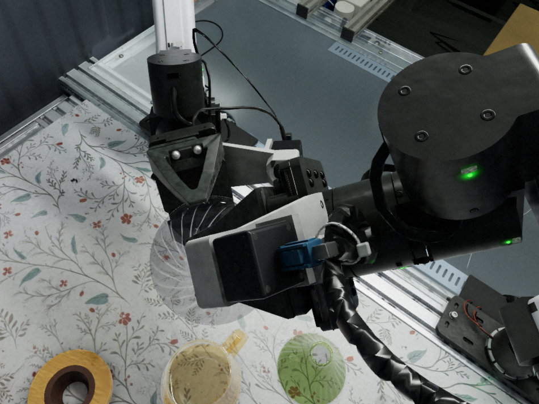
width of the green dripper at (323, 385): 93 millimeters.
